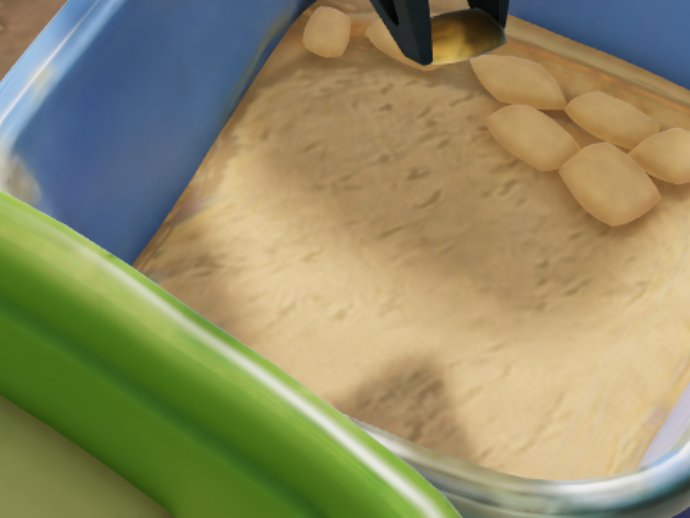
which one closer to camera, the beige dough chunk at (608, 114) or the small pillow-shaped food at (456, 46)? The small pillow-shaped food
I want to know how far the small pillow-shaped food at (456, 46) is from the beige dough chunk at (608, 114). Approx. 14.7 cm
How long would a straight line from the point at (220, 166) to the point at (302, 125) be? Approx. 3.7 cm
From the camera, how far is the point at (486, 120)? Approx. 76.3 cm
